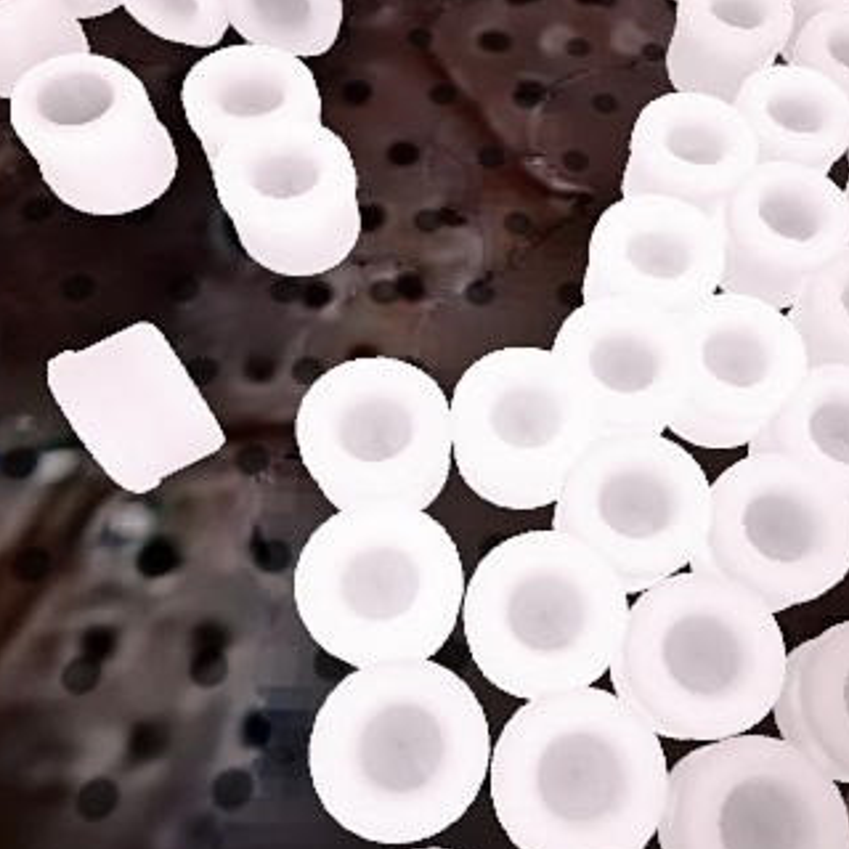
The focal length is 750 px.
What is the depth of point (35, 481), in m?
0.124
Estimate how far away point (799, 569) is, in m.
0.112
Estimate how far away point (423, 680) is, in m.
0.102
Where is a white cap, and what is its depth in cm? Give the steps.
Position in the image: (558, 746)
Opposite edges: (491, 790), (665, 761)
Apparent size = √((665 − 491)² + (790 − 761)²) = 176 px
True size ≈ 2.4 cm
Depth = focal length × true size / apparent size = 750 × 2.4 / 176 = 10.2 cm
